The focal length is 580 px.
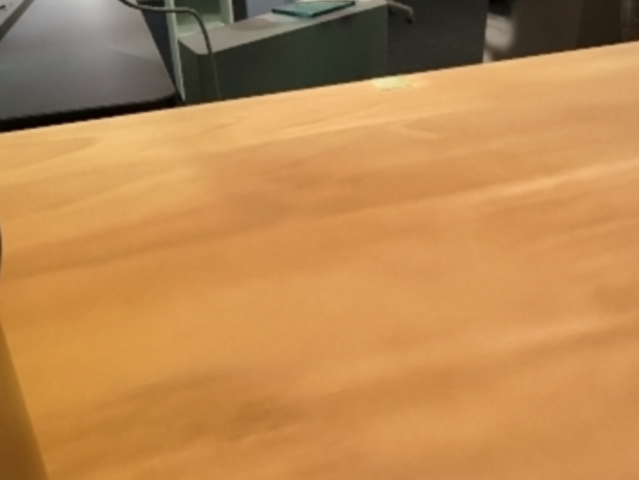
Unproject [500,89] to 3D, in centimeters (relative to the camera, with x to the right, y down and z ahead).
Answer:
(9.5, -8.1, 31.2)

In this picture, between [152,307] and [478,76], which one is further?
[478,76]

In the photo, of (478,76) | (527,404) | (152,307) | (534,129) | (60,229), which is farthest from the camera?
(478,76)

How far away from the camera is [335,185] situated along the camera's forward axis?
8.45 inches

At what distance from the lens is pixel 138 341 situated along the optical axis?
14.1cm

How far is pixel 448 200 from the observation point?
20.3 centimetres

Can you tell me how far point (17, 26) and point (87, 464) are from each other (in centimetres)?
64.7

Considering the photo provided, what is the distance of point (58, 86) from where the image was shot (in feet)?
1.275

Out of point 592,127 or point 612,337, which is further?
point 592,127

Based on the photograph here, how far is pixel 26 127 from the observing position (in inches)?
13.22

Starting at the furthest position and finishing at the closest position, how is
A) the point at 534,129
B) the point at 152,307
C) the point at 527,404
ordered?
1. the point at 534,129
2. the point at 152,307
3. the point at 527,404

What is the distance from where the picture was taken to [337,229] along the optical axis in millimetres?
187

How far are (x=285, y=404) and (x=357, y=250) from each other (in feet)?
0.206

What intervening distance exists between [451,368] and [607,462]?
3.2cm

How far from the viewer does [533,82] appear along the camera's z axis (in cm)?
32.1

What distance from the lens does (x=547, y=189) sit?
0.209m

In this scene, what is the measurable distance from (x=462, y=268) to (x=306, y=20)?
1.057m

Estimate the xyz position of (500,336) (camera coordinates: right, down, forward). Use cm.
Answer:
(4.2, 2.2, 14.3)

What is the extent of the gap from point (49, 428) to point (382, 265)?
0.309 feet

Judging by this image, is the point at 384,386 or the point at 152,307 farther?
the point at 152,307

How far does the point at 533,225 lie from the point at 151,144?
163 mm

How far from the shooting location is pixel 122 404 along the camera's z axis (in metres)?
0.124

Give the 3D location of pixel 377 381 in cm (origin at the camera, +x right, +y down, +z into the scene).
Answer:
(1.2, 3.0, 13.0)
